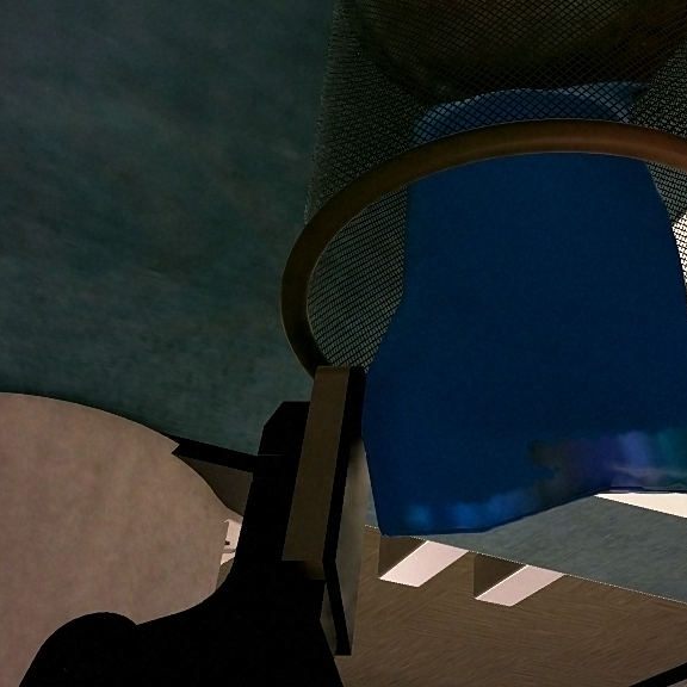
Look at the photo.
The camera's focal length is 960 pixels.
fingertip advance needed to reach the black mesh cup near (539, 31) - 11.5 centimetres
